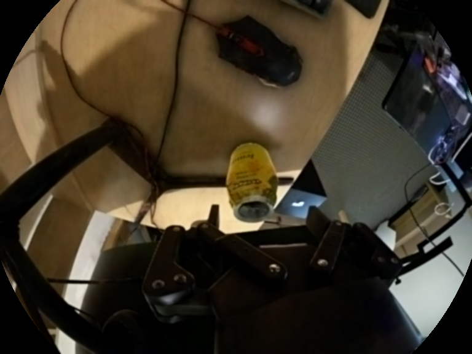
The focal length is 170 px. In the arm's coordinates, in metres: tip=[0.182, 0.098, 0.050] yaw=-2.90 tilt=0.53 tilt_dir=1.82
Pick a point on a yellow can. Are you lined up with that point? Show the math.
Yellow can: at (254, 164)
Spot straight below the gripper: (253, 132)
Offset right in the picture ~ -0.002 m
Offset up in the picture ~ -0.019 m
Picture right, in the arm's axes = (cos(yaw), sin(yaw)) = (cos(-2.90), sin(-2.90)) = (-0.971, -0.239)
Picture up, in the arm's axes = (-sin(yaw), cos(yaw)) = (0.239, -0.971)
Move = offset right * picture right + offset up * picture up = -0.002 * (-0.971, -0.239) + (-0.019) * (0.239, -0.971) = (-0.003, 0.019) m
Target = tip + move = (0.182, 0.098) + (-0.003, 0.019) = (0.179, 0.117) m
Length of the move = sqrt((-0.003)**2 + 0.019**2) = 0.019 m
Lined up (within 0.02 m)? 0.019 < 0.02, so yes
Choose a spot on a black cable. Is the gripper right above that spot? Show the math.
Black cable: at (184, 23)
Spot straight below the gripper: (253, 132)
Offset right in the picture ~ -0.100 m
Offset up in the picture ~ 0.170 m
Picture right, in the arm's axes = (cos(yaw), sin(yaw)) = (cos(-2.90), sin(-2.90)) = (-0.971, -0.239)
Picture up, in the arm's axes = (-sin(yaw), cos(yaw)) = (0.239, -0.971)
Move = offset right * picture right + offset up * picture up = -0.100 * (-0.971, -0.239) + 0.170 * (0.239, -0.971) = (0.138, -0.141) m
Target = tip + move = (0.182, 0.098) + (0.138, -0.141) = (0.320, -0.043) m
Length of the move = sqrt(0.138**2 + (-0.141)**2) = 0.197 m
Lined up (within 0.02 m)? 0.197 >= 0.02, so no
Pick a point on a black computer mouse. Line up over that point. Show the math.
Black computer mouse: at (257, 48)
Spot straight below the gripper: (253, 132)
Offset right in the picture ~ -0.010 m, ignoring height (the point only appears right of the landing spot because of the viewpoint)
Offset up in the picture ~ 0.134 m
Picture right, in the arm's axes = (cos(yaw), sin(yaw)) = (cos(-2.90), sin(-2.90)) = (-0.971, -0.239)
Picture up, in the arm's axes = (-sin(yaw), cos(yaw)) = (0.239, -0.971)
Move = offset right * picture right + offset up * picture up = -0.010 * (-0.971, -0.239) + 0.134 * (0.239, -0.971) = (0.042, -0.128) m
Target = tip + move = (0.182, 0.098) + (0.042, -0.128) = (0.224, -0.030) m
Length of the move = sqrt(0.042**2 + (-0.128)**2) = 0.135 m
Already lined up (within 0.02 m)? 0.135 >= 0.02, so no
